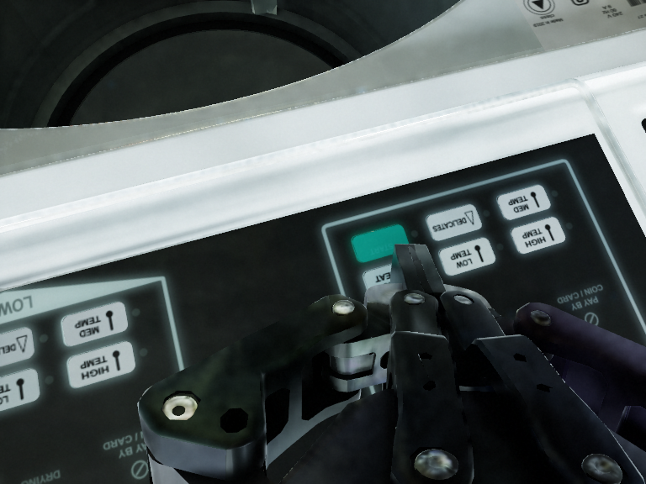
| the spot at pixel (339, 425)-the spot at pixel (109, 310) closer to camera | the spot at pixel (339, 425) |
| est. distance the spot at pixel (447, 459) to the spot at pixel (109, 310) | 15.3 cm |
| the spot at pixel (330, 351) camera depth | 11.8 cm |
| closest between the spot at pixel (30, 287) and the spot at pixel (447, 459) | the spot at pixel (447, 459) |
